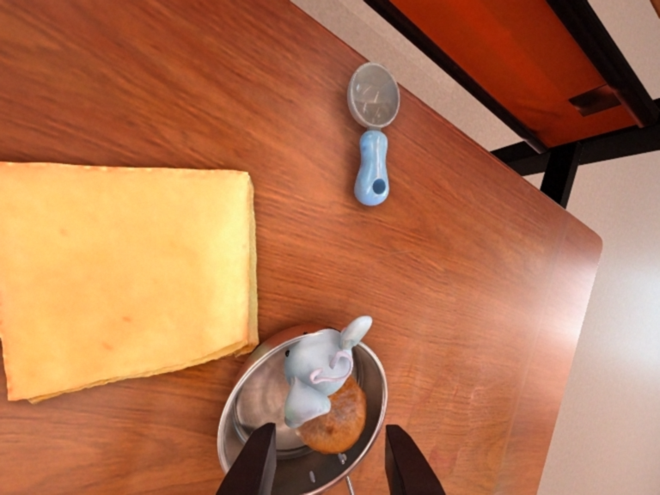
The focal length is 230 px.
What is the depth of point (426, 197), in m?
0.186
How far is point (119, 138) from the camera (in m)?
0.114
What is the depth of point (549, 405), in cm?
27.3
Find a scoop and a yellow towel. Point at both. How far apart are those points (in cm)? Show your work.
Scoop: pixel (373, 113), depth: about 16.1 cm
Yellow towel: pixel (111, 282), depth: about 11.2 cm
Gap in the image plane: about 17.4 cm
Depth gap = 16.1 - 11.2 = 4.9 cm
Straight-line distance = sqrt(gap in the image plane^2 + depth gap^2) = sqrt(17.4^2 + 4.9^2) = 18.1 cm
